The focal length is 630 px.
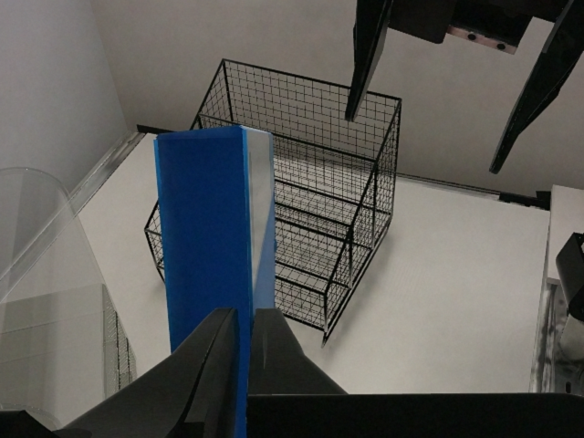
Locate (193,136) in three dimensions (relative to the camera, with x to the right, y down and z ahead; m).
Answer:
(-0.029, -0.024, 0.185)

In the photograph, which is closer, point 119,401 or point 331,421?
point 331,421

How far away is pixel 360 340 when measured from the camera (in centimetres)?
79.8

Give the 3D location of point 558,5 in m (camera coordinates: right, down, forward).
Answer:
(0.152, -0.121, 0.357)

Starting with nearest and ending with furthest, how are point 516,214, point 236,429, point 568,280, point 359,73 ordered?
point 236,429 → point 359,73 → point 568,280 → point 516,214

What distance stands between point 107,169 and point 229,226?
88.4 cm

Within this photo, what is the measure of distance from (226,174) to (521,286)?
0.662 meters

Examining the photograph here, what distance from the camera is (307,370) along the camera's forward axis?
101 millimetres

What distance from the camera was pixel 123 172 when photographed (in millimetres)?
1068

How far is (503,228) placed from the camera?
3.031ft

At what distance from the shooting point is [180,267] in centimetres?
15.4

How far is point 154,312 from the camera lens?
2.786 feet

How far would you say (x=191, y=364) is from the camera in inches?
4.09

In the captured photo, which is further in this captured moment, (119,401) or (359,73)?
(359,73)

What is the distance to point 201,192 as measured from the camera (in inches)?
7.83

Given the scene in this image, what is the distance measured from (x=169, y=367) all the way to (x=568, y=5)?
0.330m

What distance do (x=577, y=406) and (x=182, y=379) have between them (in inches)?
2.80
